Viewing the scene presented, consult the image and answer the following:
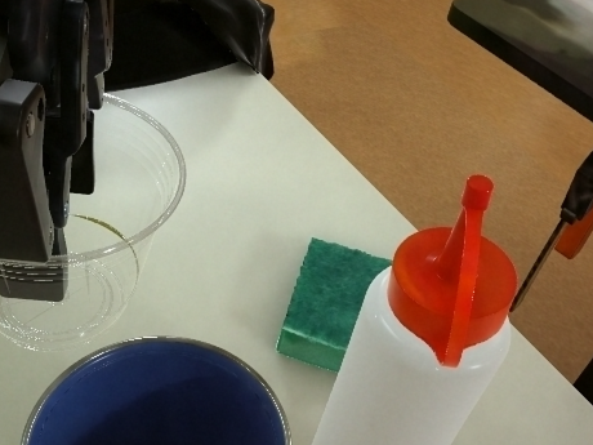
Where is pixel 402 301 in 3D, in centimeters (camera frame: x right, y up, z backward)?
(3.4, -2.5, -22.8)

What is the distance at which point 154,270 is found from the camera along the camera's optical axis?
0.443 metres

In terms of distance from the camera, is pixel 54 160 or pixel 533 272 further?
pixel 533 272

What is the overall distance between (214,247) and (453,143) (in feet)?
5.242

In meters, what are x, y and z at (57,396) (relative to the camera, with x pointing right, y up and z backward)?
(-0.091, -0.067, -0.274)

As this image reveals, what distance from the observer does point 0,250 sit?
0.647 feet

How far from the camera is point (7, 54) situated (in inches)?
6.89

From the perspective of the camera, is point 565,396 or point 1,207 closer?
point 1,207

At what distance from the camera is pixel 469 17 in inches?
24.41

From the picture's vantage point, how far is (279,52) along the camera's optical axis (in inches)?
85.08

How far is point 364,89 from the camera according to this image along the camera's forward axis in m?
2.093

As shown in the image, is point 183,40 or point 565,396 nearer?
point 565,396

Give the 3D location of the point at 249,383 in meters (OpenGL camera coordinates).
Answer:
(-0.019, -0.066, -0.293)

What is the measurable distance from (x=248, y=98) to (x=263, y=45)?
139 mm

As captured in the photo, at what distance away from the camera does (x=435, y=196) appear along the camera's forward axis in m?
1.787

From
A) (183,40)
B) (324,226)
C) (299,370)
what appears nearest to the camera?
(299,370)

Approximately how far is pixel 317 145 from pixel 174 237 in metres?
0.156

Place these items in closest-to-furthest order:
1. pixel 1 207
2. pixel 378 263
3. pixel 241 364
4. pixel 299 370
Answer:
1. pixel 1 207
2. pixel 241 364
3. pixel 299 370
4. pixel 378 263

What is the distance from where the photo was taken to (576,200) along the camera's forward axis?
556 millimetres

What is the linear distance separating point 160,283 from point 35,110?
274mm

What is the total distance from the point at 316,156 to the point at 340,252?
125mm

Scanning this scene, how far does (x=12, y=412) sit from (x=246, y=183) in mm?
228

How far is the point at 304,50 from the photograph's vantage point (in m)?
2.193
